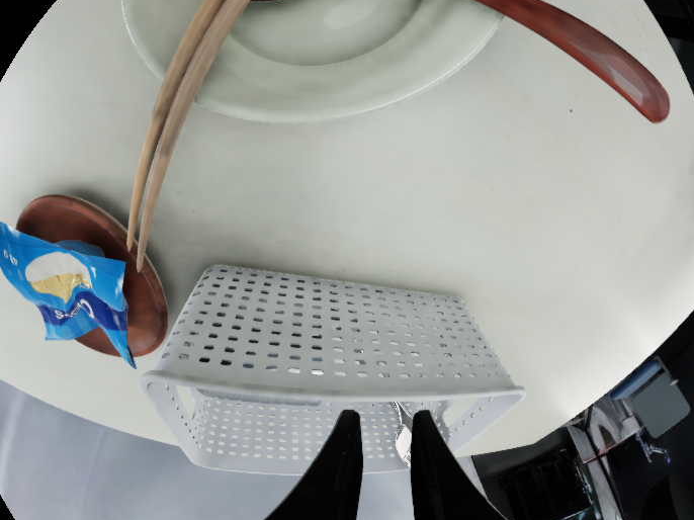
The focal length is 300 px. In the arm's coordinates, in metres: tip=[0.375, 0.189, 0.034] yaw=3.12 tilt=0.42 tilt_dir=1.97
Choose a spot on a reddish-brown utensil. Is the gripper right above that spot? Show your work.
Reddish-brown utensil: pixel (658, 104)
Going straight down, the gripper lands at: (353, 244)
Gap right in the picture ≈ 0.100 m
Gap up in the picture ≈ 0.109 m
Picture right, in the arm's axes = (cos(yaw), sin(yaw)) = (cos(3.12), sin(3.12)) = (-1.000, 0.022)
Picture up, in the arm's axes = (-sin(yaw), cos(yaw)) = (-0.022, -1.000)
Move = gap right × picture right + gap up × picture up = 0.100 × (-1.000, 0.022) + 0.109 × (-0.022, -1.000) = (-0.102, -0.107) m
New position = tip + move = (0.375, 0.189) + (-0.102, -0.107) = (0.273, 0.082) m
Distance to move = √((-0.102)² + (-0.107)²) = 0.148 m
Lined up (within 0.02 m)? 0.148 ≥ 0.02, so no
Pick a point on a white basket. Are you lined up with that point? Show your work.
White basket: pixel (409, 337)
Going straight down, the gripper lands at: (353, 244)
Gap right in the picture ≈ 0.025 m
Gap up in the picture ≈ -0.035 m
Picture right, in the arm's axes = (cos(yaw), sin(yaw)) = (cos(3.12), sin(3.12)) = (-1.000, 0.022)
Picture up, in the arm's axes = (-sin(yaw), cos(yaw)) = (-0.022, -1.000)
Move = gap right × picture right + gap up × picture up = 0.025 × (-1.000, 0.022) + (-0.035) × (-0.022, -1.000) = (-0.024, 0.036) m
New position = tip + move = (0.375, 0.189) + (-0.024, 0.036) = (0.351, 0.225) m
Distance to move = √((-0.024)² + 0.036²) = 0.043 m
Lined up (within 0.02 m)? 0.043 ≥ 0.02, so no
